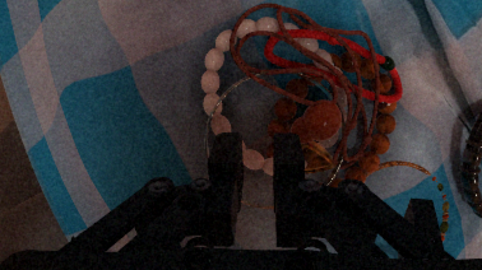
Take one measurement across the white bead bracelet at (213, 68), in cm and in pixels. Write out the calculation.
Physical size: about 3.4 cm
Edge pixels: (205, 111), (221, 33)
Size in pixels = sqrt((221 - 205)^2 + (111 - 33)^2) = 80 px
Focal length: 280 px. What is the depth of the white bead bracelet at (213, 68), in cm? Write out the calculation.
Distance = focal length * physical size / size in pixels = 280 * 3.4 / 80 = 11.9 cm
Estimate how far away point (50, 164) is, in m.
0.119
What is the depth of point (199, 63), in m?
0.128
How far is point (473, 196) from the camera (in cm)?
10.9
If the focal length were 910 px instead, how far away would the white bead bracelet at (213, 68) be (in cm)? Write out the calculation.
Distance = focal length * physical size / size in pixels = 910 * 3.4 / 80 = 38.7 cm
